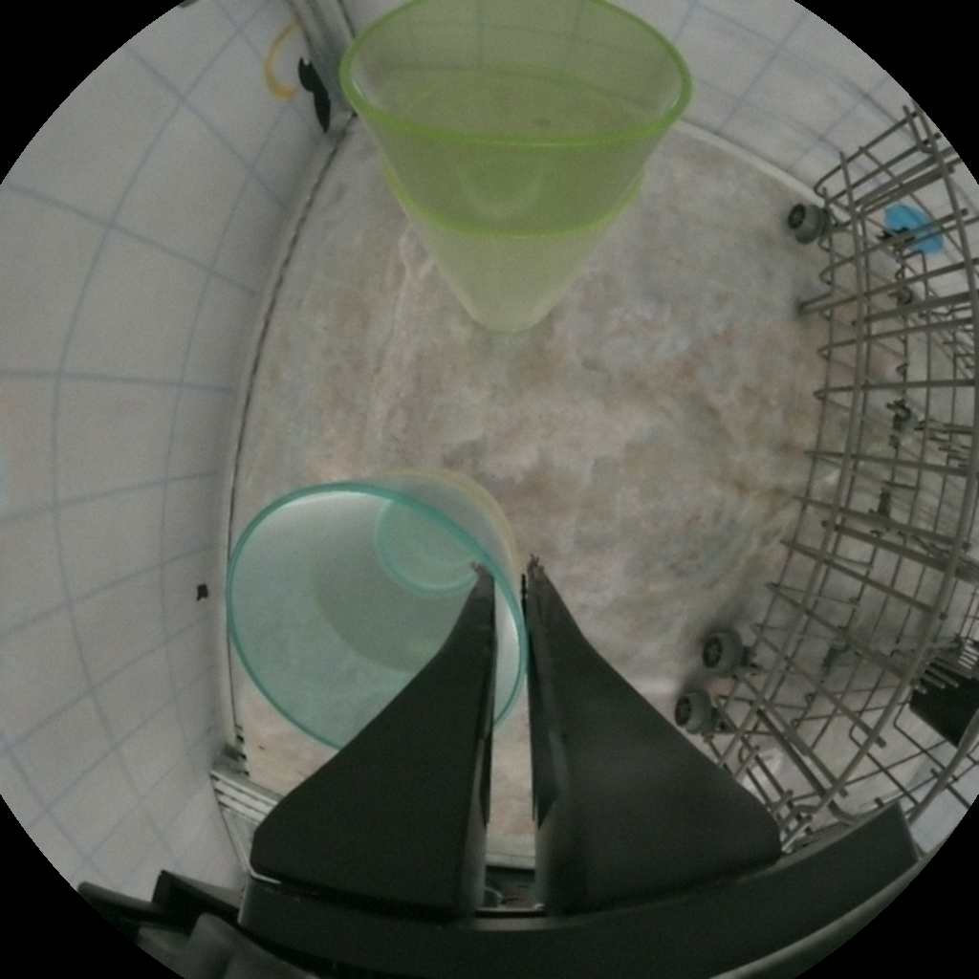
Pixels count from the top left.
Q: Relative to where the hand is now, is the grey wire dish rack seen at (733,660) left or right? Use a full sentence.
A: To bring the tool in line with the grey wire dish rack seen at (733,660), nudge it right.
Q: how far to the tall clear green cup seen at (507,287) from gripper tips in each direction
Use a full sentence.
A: For the tool tip to get to the tall clear green cup seen at (507,287), move it 0.0in to the left, 2.6in up and 3.2in forward.
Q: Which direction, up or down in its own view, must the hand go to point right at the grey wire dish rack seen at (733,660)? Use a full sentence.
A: To face the grey wire dish rack seen at (733,660) head-on, the arm should shift in its camera frame down.
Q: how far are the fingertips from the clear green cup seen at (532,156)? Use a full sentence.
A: The distance separating the clear green cup seen at (532,156) from the fingertips is 3.8in.
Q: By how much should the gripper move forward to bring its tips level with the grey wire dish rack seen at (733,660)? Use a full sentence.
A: The forward distance from the fingertips along the gripper's pointing direction to the grey wire dish rack seen at (733,660) is 2.3in.
